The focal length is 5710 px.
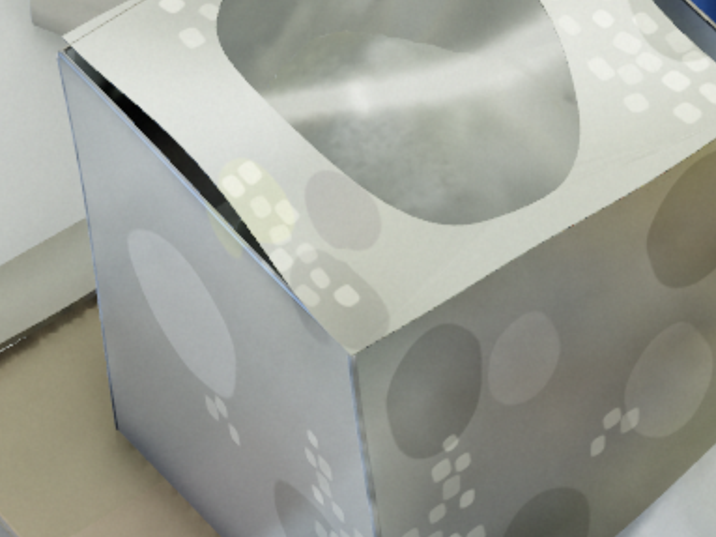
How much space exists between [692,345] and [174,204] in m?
0.120

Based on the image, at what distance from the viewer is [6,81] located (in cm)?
144.9

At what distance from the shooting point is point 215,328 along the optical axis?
1.208m

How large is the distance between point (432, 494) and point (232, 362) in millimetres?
53

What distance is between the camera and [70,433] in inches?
51.32

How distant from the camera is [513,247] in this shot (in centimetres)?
115.9

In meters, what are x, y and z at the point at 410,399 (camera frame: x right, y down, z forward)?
(0.011, 0.027, 1.168)

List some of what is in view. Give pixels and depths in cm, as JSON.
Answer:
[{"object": "grey tissue box", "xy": [331, 116], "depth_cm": 118.1}]

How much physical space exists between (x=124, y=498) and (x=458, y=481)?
0.118m

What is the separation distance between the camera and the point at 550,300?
3.865ft

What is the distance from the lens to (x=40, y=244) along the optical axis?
136.3 centimetres

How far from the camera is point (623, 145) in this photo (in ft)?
3.856

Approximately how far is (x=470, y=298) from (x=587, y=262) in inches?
1.26

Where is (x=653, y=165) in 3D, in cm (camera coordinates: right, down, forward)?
(6.1, -2.1, 117.2)

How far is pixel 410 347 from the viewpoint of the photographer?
1156mm
